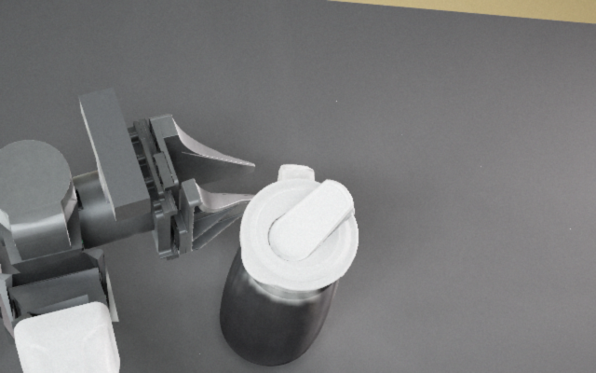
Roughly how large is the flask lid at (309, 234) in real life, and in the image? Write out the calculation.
Actual size ≈ 8.7 cm
Edge pixels: (240, 234), (358, 234)
Size in the image = 358 − 240 = 118 px
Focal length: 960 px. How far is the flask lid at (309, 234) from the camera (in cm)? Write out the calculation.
Distance = focal length × actual size / size in the image = 960 × 8.7 / 118 = 70.8 cm
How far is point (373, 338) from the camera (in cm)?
91.6
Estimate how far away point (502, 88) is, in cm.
104.5
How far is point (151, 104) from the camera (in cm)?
98.4
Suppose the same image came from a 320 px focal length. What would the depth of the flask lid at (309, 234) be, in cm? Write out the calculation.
Distance = focal length × actual size / size in the image = 320 × 8.7 / 118 = 23.6 cm
